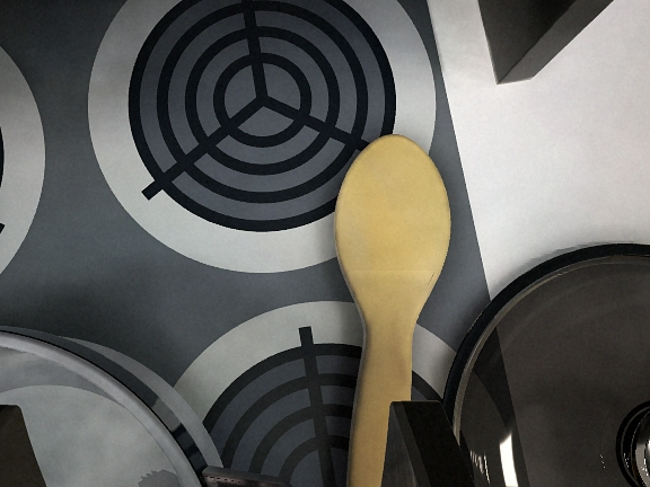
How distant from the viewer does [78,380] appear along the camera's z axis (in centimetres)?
18.9

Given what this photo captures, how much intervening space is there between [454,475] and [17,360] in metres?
0.159

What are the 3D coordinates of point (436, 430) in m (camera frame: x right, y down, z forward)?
(0.014, 0.024, 0.079)

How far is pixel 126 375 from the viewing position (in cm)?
14.5

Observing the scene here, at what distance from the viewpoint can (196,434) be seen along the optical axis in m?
0.162

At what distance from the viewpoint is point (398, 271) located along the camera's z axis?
19.2cm

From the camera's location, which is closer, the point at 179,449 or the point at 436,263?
the point at 179,449

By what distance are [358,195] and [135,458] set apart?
0.107 m

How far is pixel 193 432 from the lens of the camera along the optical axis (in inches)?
6.28

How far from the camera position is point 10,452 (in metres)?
0.080

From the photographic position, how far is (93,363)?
0.453ft

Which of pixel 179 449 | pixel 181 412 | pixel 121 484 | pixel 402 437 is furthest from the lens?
pixel 121 484

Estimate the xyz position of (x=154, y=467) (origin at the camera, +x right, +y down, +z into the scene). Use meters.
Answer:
(-0.052, 0.069, 0.188)

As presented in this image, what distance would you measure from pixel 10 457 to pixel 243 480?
2.66 inches

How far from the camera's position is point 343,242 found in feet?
0.634

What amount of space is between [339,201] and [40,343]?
0.323ft
